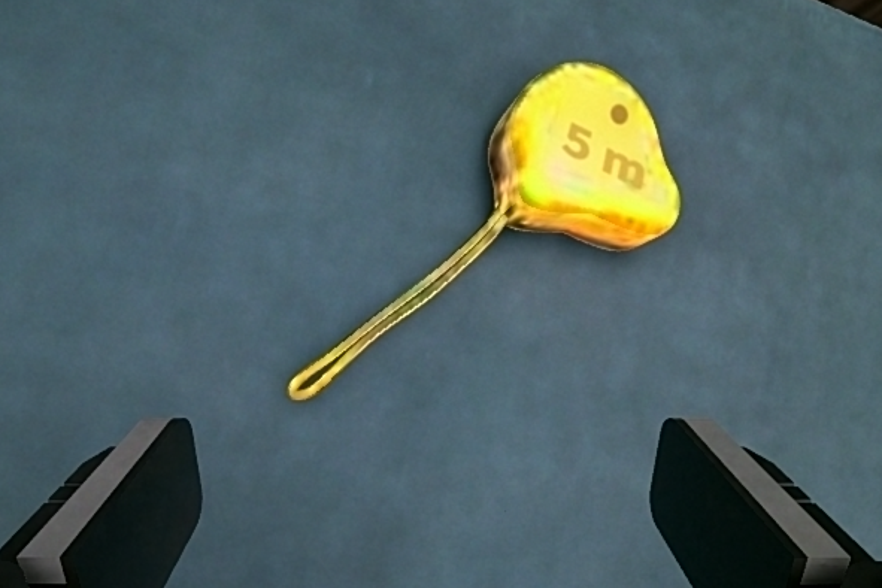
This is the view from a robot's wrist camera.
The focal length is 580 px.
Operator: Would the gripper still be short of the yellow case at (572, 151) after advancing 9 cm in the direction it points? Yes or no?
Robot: yes
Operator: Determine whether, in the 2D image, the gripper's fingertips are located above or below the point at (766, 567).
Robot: above
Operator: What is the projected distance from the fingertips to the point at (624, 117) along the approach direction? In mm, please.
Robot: 166
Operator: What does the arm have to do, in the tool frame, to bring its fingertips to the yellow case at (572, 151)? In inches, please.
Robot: right by 2.5 / up by 1.8 / forward by 6.0
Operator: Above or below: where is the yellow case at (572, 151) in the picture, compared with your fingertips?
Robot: above
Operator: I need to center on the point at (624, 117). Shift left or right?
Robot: right
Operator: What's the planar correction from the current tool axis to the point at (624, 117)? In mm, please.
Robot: right by 87 / up by 60
